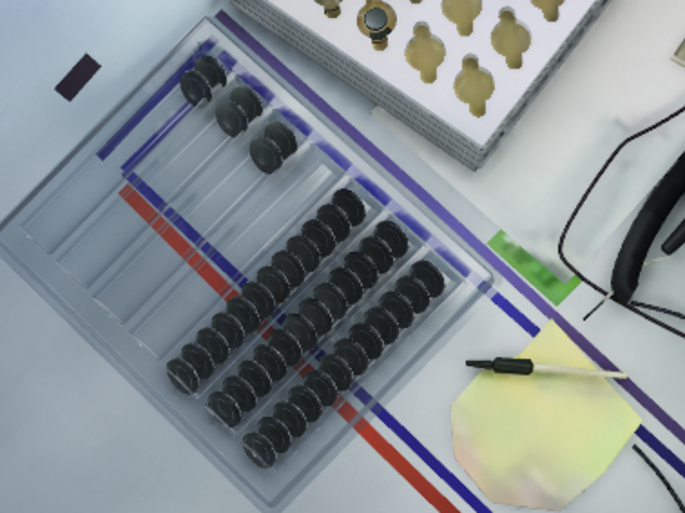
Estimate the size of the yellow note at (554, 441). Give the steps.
Real size ≈ 13.0 cm
Edge pixels: (453, 434), (623, 446)
Size in the image = √((623 - 453)² + (446 - 434)²) = 170 px
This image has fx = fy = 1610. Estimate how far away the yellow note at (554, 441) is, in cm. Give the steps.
Distance = focal length × real size / size in the image = 1610 × 13.0 / 170 = 123.1 cm
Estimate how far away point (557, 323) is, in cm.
126.4
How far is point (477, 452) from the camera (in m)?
1.254
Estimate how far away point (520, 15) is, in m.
1.232
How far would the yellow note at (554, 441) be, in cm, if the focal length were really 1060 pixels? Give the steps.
Distance = focal length × real size / size in the image = 1060 × 13.0 / 170 = 81.1 cm
